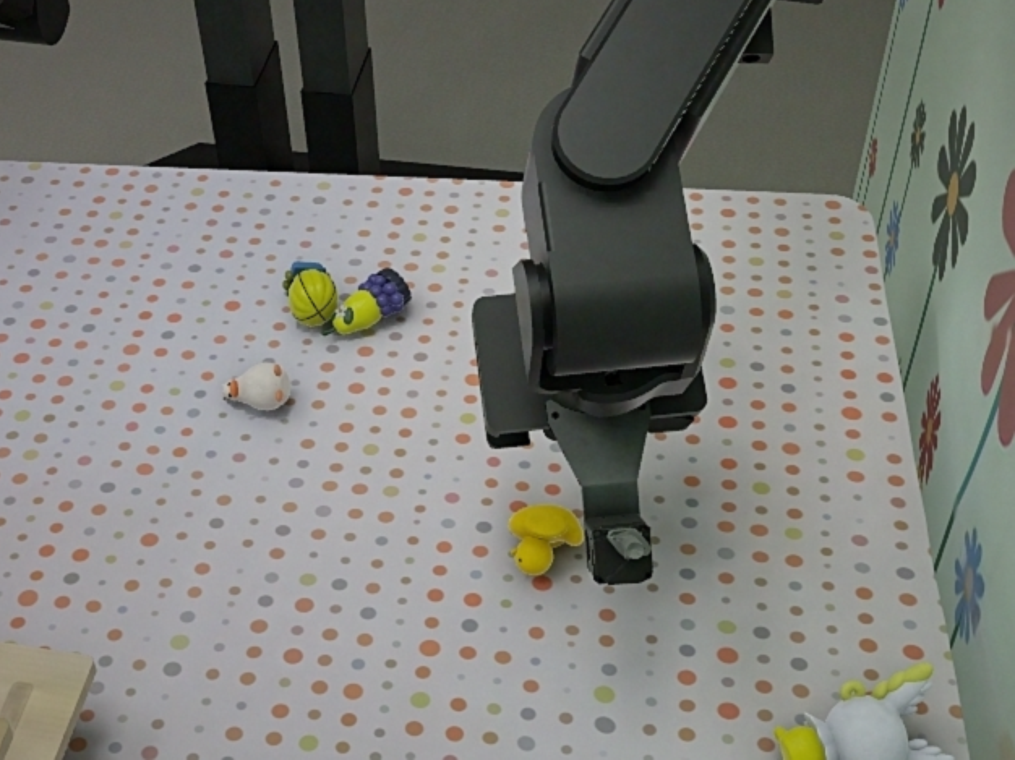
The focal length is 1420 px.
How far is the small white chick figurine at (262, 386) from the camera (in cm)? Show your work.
Real span ≈ 4.1 cm
Edges: (222, 386), (290, 386)
Span in pixels = 290 - 222 = 68 px
Distance from the camera = focal length · real span / span in pixels = 1420 · 4.1 / 68 = 85.6 cm
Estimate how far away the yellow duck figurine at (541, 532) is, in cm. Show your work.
Real span ≈ 3.8 cm
Edges: (513, 555), (570, 510)
Span in pixels = √((570 - 513)² + (555 - 510)²) = 73 px
Distance from the camera = focal length · real span / span in pixels = 1420 · 3.8 / 73 = 73.9 cm
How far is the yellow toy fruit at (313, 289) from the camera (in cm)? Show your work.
Real span ≈ 3.0 cm
Edges: (288, 302), (332, 281)
Span in pixels = √((332 - 288)² + (302 - 281)²) = 49 px
Distance from the camera = focal length · real span / span in pixels = 1420 · 3.0 / 49 = 86.9 cm
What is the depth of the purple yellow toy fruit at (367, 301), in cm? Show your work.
Real span ≈ 5.1 cm
Edges: (332, 320), (405, 282)
Span in pixels = √((405 - 332)² + (320 - 282)²) = 82 px
Distance from the camera = focal length · real span / span in pixels = 1420 · 5.1 / 82 = 88.3 cm
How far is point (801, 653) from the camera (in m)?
0.700
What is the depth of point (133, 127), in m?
2.285
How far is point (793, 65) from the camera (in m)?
2.313
